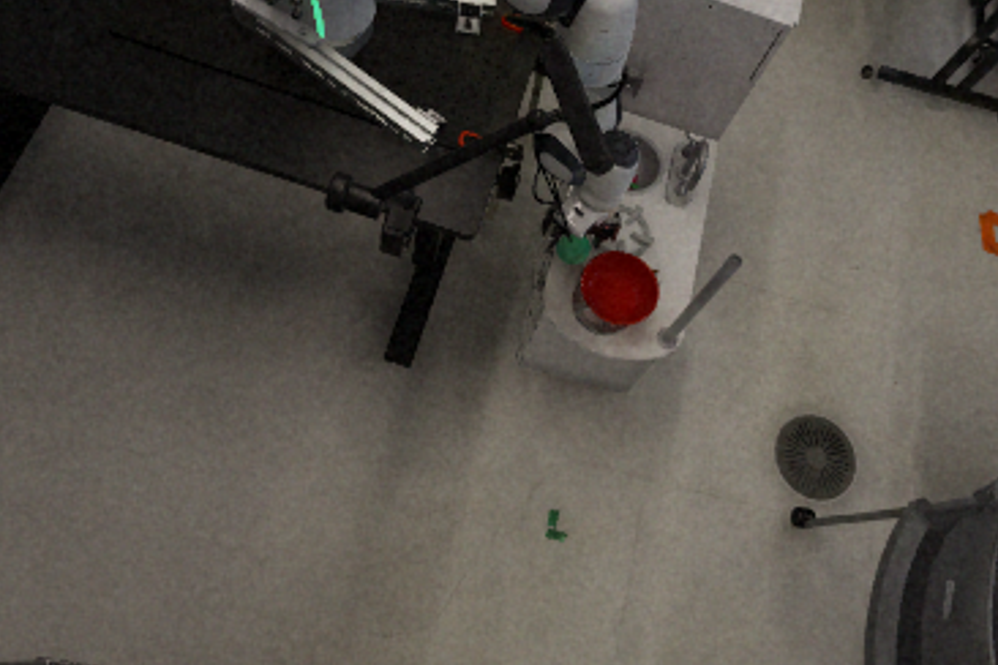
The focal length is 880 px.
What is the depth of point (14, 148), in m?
1.98
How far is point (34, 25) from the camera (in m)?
1.35
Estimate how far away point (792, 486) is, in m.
2.23
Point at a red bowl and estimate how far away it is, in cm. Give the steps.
Position in the image: (636, 292)
Edge pixels: (580, 287), (659, 287)
Apparent span = 659 - 580 = 79 px
Physical span ≈ 15.7 cm
Depth = focal length * physical span / apparent span = 880 * 15.7 / 79 = 174.9 cm
